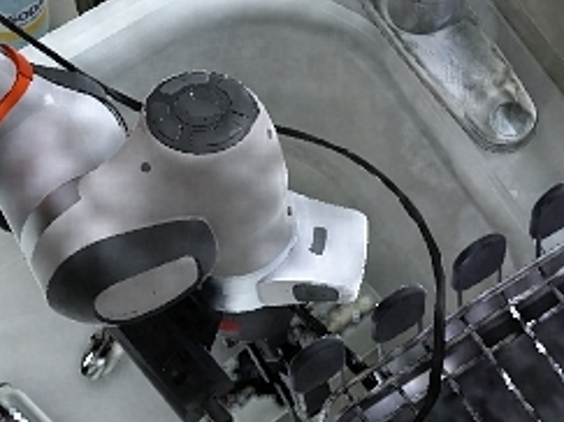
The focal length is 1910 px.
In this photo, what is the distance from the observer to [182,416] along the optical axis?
1.274 m

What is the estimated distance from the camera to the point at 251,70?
1459 millimetres

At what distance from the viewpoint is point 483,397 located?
1263 millimetres

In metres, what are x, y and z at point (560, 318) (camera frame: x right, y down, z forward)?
(0.186, 0.072, 1.282)

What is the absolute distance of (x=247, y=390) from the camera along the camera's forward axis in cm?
142.6

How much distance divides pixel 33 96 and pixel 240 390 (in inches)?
12.42

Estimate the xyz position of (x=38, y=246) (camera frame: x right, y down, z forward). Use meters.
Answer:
(-0.153, 0.023, 1.200)

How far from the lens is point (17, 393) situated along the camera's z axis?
1434 millimetres

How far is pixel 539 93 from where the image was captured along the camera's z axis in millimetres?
1357

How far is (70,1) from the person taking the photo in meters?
1.671

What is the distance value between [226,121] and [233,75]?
0.294 meters

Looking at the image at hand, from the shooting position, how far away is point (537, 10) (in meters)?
1.357
